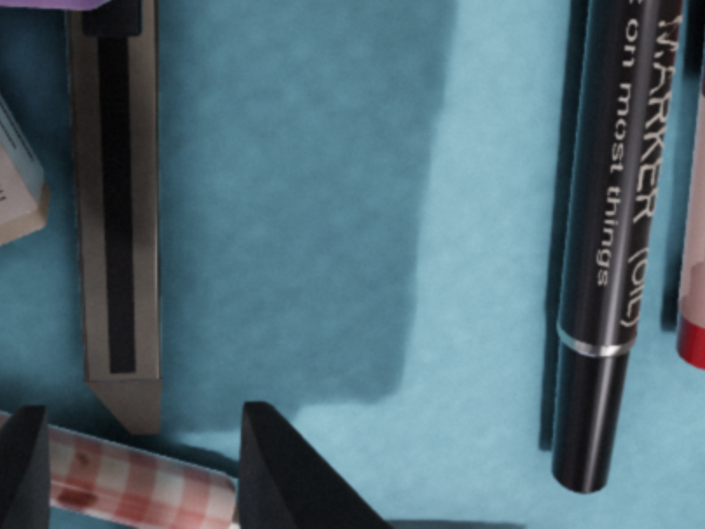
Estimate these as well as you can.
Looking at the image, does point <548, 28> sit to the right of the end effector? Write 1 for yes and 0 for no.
1
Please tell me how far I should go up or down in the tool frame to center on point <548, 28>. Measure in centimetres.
4cm up
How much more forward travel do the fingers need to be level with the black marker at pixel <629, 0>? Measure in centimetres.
~2cm
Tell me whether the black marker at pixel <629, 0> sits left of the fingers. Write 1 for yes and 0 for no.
0
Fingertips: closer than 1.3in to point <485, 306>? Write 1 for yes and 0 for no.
0
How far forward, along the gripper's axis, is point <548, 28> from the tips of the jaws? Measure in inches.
~1in
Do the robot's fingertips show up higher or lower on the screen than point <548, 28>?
lower
